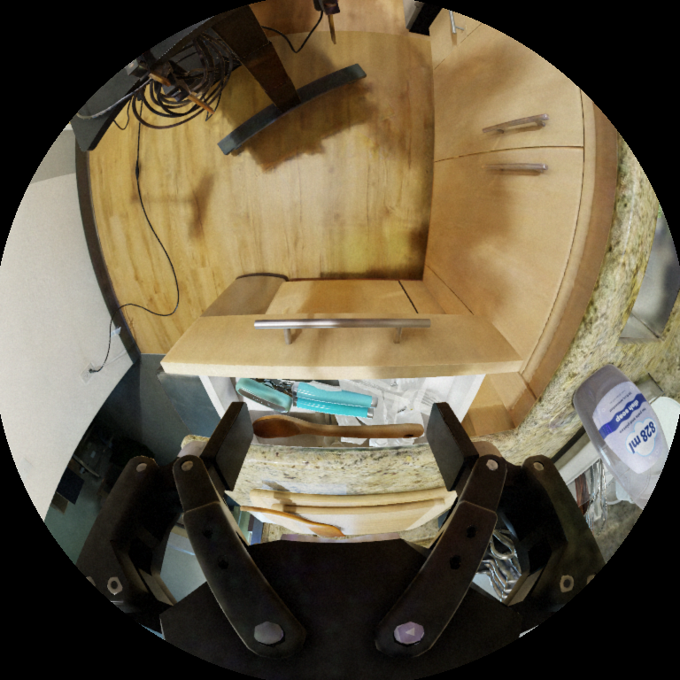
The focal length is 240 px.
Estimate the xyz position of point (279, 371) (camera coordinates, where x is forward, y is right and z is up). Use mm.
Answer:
(249, -65, -34)

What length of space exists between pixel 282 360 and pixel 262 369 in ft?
0.080

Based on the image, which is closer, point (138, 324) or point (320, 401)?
point (320, 401)

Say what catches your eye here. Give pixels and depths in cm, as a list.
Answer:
- teal handled utensil [314,398]: 34.0 cm
- wooden spoon [273,426]: 42.4 cm
- dish soap bottle [598,393]: 18.1 cm
- smaller wooden cutting board [419,515]: 39.6 cm
- cabinet door [518,270]: 35.1 cm
- wooden spatula [327,533]: 44.0 cm

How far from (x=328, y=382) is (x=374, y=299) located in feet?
1.558

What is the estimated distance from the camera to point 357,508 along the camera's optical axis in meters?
0.362

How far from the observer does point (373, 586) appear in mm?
32

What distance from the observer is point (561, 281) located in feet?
0.806

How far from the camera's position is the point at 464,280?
0.576 meters

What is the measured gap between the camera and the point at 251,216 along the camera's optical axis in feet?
2.808

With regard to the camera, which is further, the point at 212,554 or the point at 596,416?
the point at 596,416

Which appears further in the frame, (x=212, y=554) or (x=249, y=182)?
(x=249, y=182)

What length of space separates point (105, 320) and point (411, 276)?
1745 millimetres

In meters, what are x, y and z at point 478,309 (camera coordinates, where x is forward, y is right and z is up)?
(0.513, 0.337, 0.074)

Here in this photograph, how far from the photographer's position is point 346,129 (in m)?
0.658

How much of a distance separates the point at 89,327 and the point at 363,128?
1.679 metres

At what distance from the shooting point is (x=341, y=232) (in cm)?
90.8

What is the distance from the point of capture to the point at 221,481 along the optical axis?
7.2cm
